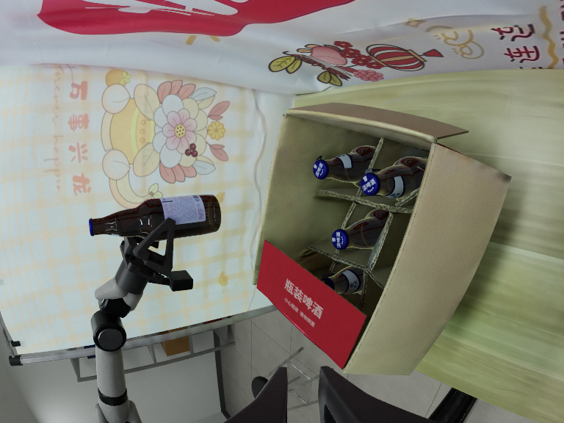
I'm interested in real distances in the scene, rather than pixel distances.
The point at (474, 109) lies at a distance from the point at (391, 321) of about 38 cm.
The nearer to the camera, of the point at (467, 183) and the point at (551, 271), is the point at (467, 183).
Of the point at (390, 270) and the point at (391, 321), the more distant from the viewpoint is the point at (390, 270).
